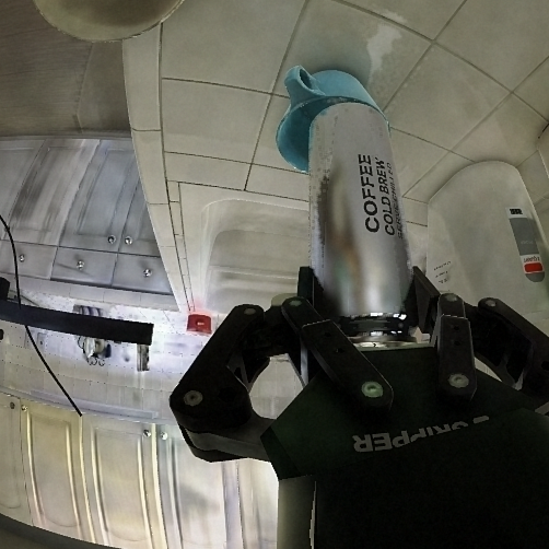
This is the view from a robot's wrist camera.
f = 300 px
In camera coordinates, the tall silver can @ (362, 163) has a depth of 15.2 centimetres.
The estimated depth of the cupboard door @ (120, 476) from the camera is 108.4 centimetres.
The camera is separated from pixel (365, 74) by 22.6 centimetres.
